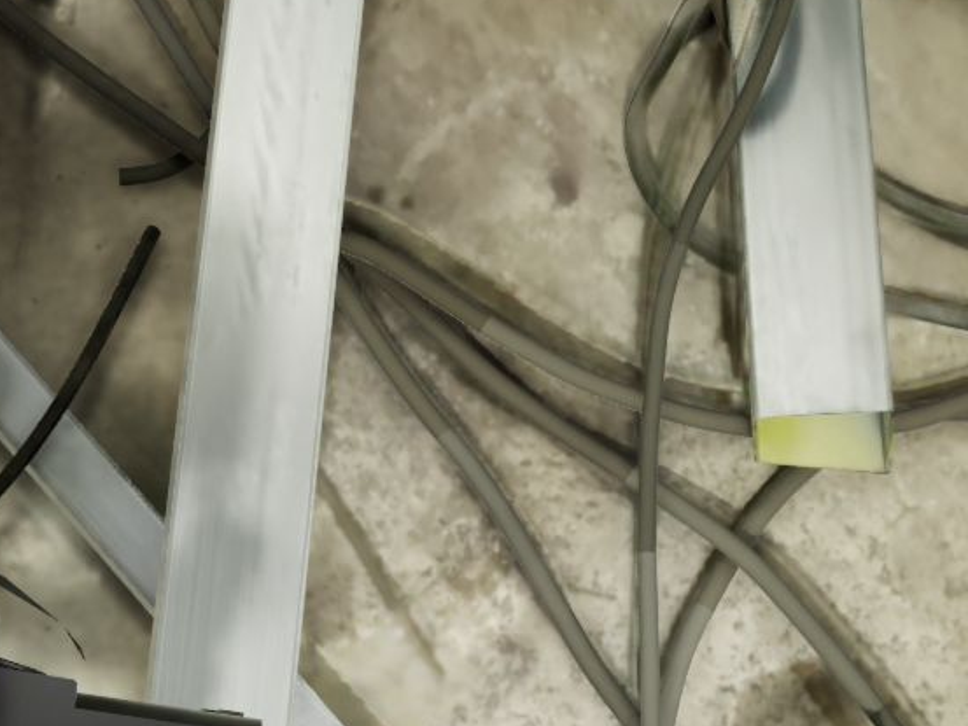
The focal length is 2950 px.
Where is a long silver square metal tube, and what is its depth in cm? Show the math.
Position in the image: (307, 98)
Edge pixels: (180, 381), (325, 395)
Apparent size = √((325 − 180)² + (395 − 381)²) = 146 px
Physical size ≈ 5.2 cm
Distance from the camera = focal length × physical size / apparent size = 2950 × 5.2 / 146 = 105.1 cm
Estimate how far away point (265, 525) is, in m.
1.022
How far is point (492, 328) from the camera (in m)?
1.119
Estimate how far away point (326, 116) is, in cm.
107.0
